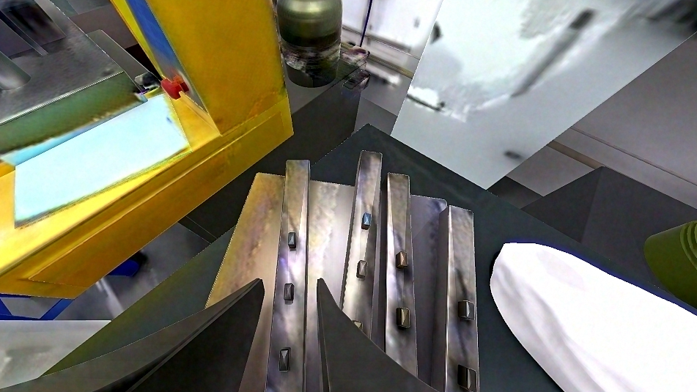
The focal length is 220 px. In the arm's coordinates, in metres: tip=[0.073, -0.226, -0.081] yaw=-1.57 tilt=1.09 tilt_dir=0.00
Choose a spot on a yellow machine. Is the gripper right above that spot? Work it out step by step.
Yellow machine: pixel (238, 69)
Spot straight below the gripper: (292, 286)
Offset right in the picture ≈ -0.114 m
Offset up in the picture ≈ 0.310 m
Picture right, in the arm's axes = (cos(yaw), sin(yaw)) = (cos(-1.57), sin(-1.57)) = (0.001, -1.000)
Picture up, in the arm's axes = (-sin(yaw), cos(yaw)) = (1.000, 0.001)
Move = offset right × picture right + offset up × picture up = -0.114 × (0.001, -1.000) + 0.310 × (1.000, 0.001) = (0.310, 0.114) m
Goal = tip + move = (0.073, -0.226) + (0.310, 0.114) = (0.383, -0.112) m
Length of the move = √(0.310² + 0.114²) = 0.330 m
Lined up (within 0.02 m)? 0.330 ≥ 0.02, so no
